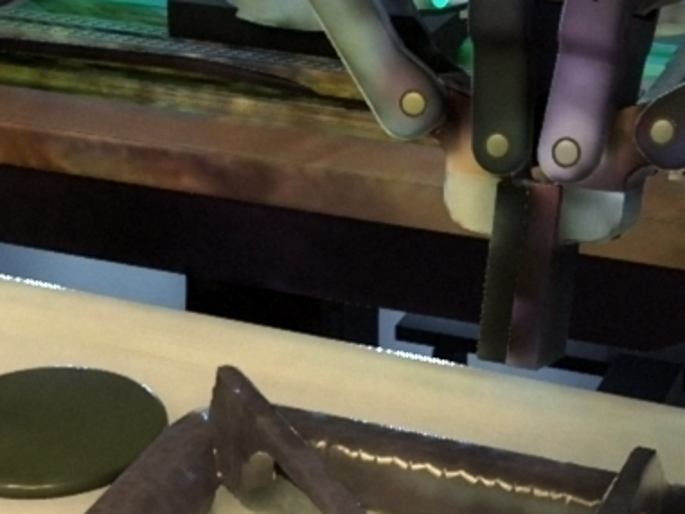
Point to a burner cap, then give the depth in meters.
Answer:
[11,417], 0.543 meters

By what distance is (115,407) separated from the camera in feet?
1.800

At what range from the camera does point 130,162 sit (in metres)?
1.156

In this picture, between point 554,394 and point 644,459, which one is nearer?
point 644,459

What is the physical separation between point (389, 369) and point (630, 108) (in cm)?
20.2

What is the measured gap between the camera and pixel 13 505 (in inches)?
20.16

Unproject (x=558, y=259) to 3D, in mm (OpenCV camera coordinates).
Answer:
(43, 1, 393)

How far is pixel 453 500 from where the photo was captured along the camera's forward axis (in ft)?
1.684

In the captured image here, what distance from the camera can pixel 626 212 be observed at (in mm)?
389

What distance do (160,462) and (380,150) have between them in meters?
0.626

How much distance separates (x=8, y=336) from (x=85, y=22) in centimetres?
65.5

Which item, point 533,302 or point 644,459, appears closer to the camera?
point 533,302

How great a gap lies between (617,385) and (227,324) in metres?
1.671

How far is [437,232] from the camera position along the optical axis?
1100mm

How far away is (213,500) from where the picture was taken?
0.524 meters

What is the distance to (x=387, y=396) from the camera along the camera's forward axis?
21.99 inches

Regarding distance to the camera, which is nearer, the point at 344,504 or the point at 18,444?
the point at 344,504

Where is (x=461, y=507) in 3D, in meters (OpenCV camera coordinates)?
(0.031, 0.066, 0.513)
